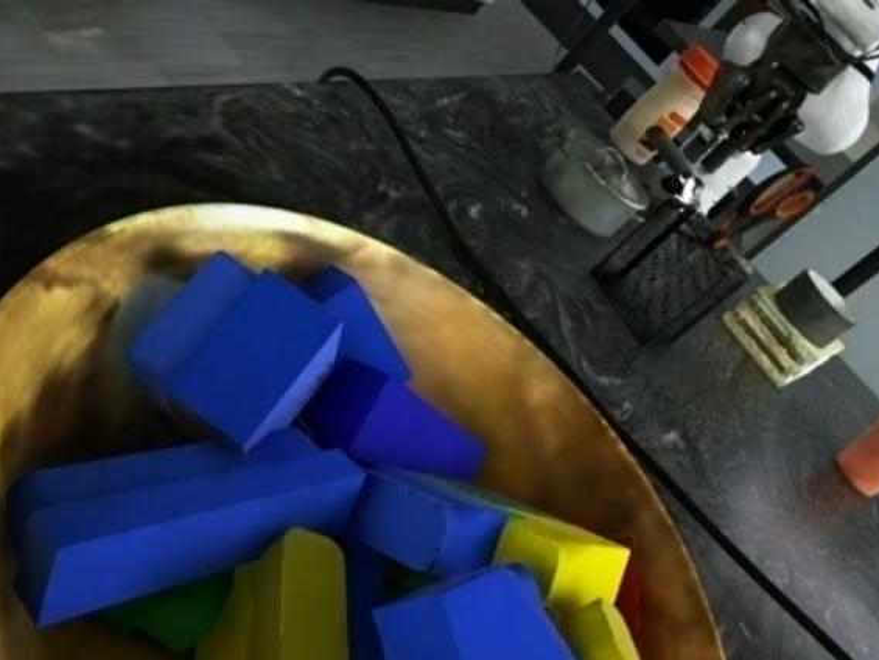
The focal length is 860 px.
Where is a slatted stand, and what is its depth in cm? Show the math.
Pixel: (815, 357)
Endpoints: (750, 292), (812, 368)
Size in pixels = √((812 - 750)² + (368 - 292)²) = 98 px
Physical size ≈ 12.1 cm
Distance from the camera = focal length × physical size / size in pixels = 860 × 12.1 / 98 = 106.2 cm
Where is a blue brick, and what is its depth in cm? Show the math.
Pixel: (271, 338)
Endpoints: (177, 426), (289, 283)
Size in pixels = √((289 - 177)² + (426 - 283)²) = 182 px
Physical size ≈ 7.7 cm
Distance from the camera = focal length × physical size / size in pixels = 860 × 7.7 / 182 = 36.4 cm
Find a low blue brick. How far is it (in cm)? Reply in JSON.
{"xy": [91, 537], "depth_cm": 26.2}
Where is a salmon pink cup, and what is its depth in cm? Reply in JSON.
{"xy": [873, 472], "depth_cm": 96.4}
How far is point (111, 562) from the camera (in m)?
0.272
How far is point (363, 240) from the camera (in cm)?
44.1
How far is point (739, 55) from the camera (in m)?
1.328
